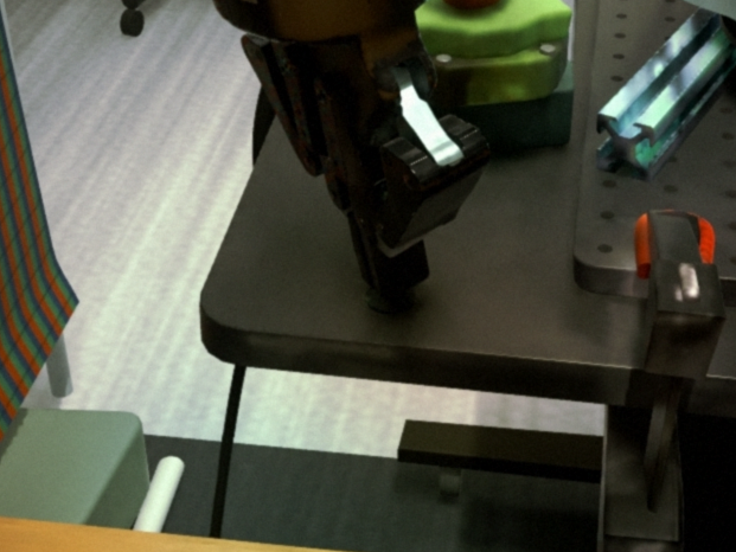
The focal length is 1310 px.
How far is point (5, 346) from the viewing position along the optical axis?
4.901ft

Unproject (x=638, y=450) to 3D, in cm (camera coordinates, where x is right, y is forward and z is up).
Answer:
(10.4, 50.3, -6.7)

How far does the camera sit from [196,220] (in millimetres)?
2146

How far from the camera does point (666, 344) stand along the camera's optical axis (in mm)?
432

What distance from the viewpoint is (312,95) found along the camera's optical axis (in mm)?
450

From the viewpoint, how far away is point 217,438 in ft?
5.595

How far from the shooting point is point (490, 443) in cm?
156.6

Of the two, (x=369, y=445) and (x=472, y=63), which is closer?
(x=472, y=63)

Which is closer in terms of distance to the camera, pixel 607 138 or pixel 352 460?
pixel 607 138

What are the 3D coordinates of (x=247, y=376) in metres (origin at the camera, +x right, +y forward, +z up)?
(-0.168, 1.812, -0.139)

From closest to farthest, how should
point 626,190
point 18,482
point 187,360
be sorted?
point 626,190 → point 18,482 → point 187,360

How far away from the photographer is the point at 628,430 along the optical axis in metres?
0.514

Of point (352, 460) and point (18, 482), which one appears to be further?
point (352, 460)

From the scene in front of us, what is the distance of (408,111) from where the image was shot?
1.348 ft

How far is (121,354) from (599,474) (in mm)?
710

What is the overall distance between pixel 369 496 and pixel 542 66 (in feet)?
3.615

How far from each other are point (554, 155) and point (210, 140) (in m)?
1.820

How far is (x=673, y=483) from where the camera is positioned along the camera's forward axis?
0.485 metres

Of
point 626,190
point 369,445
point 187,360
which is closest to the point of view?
point 626,190

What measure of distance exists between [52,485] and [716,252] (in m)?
1.079

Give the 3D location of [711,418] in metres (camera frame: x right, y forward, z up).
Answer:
(0.264, 1.003, -0.110)

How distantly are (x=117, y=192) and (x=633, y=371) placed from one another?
1.836 meters

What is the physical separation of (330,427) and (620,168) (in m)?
1.194
